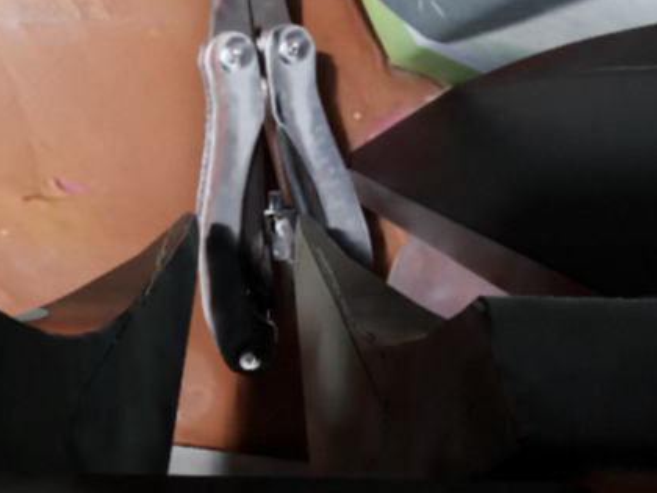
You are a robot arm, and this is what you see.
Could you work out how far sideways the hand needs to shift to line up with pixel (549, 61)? Right: 8.9 centimeters.
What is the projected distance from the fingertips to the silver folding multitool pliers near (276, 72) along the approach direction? 3.9 centimeters.
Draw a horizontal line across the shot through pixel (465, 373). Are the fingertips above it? Yes.
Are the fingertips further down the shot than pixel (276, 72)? Yes.
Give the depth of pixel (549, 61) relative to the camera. 17.4 centimeters.
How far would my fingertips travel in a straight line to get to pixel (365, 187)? 4.8 centimeters.
